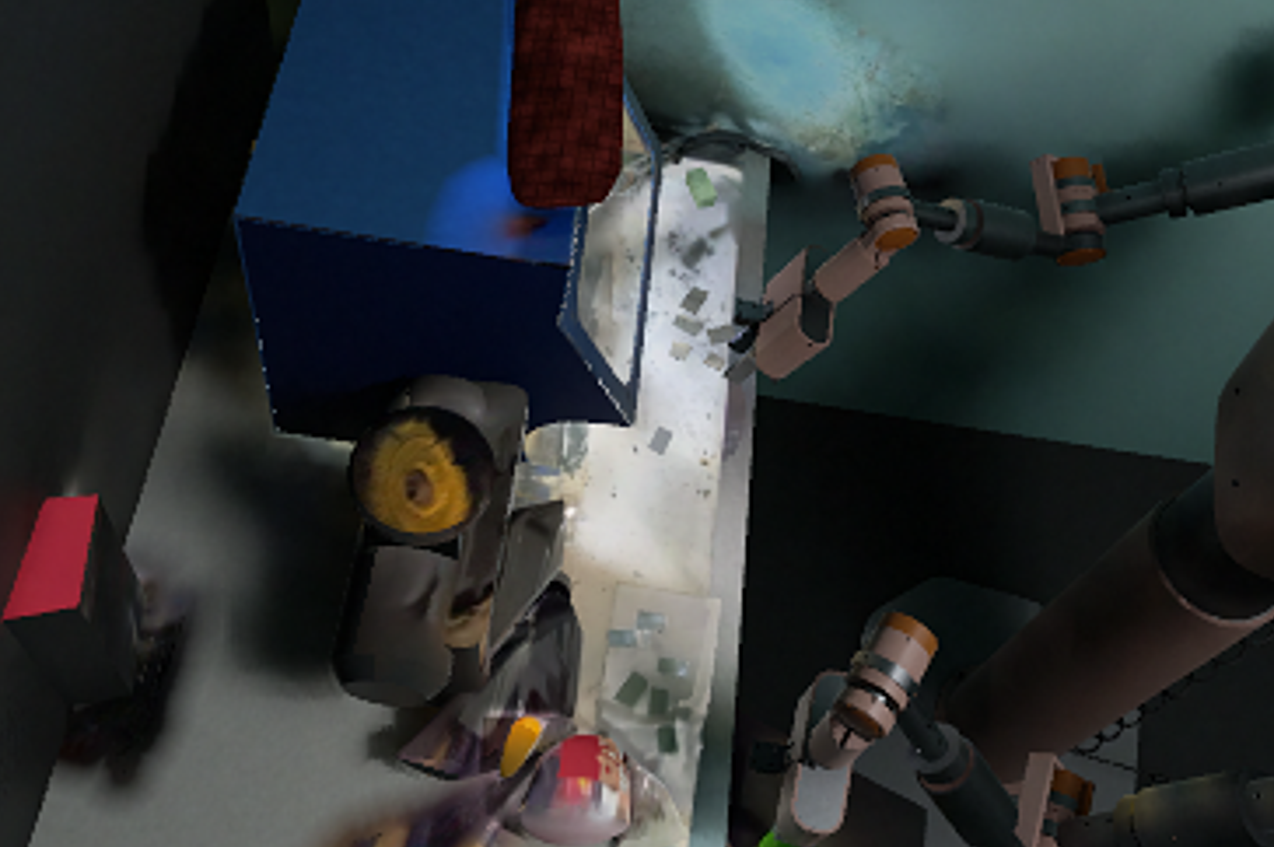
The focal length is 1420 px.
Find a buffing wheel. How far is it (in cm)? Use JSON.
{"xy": [407, 467], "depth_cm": 134.0}
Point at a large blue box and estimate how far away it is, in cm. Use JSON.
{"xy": [418, 274], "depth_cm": 134.1}
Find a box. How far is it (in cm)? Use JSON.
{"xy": [68, 554], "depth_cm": 127.6}
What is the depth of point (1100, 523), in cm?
259.1
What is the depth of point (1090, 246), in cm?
169.3
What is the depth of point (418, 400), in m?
1.457
